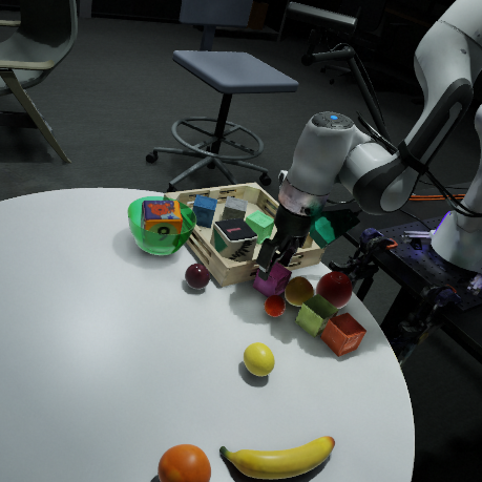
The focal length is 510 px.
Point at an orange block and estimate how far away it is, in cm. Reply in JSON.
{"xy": [336, 332], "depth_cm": 97.2}
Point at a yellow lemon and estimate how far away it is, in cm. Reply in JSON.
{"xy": [256, 356], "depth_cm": 86.8}
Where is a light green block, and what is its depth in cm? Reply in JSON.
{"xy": [313, 308], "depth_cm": 99.8}
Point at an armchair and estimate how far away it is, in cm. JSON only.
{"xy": [13, 75], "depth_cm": 244.3}
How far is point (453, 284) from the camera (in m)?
1.21
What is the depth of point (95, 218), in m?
1.19
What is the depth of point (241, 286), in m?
1.09
